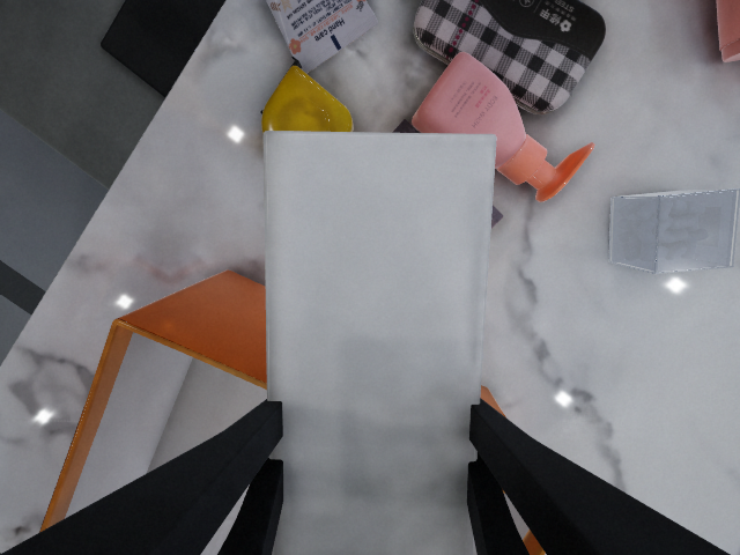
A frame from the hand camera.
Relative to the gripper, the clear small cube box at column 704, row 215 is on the right.
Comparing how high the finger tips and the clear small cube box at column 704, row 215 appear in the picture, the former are lower.
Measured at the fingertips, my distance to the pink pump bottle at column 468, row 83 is 169 mm.
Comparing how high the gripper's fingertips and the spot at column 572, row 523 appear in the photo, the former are higher.
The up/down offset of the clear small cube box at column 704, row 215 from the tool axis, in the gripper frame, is 33 mm up.
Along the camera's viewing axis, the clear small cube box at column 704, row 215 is 201 mm out.
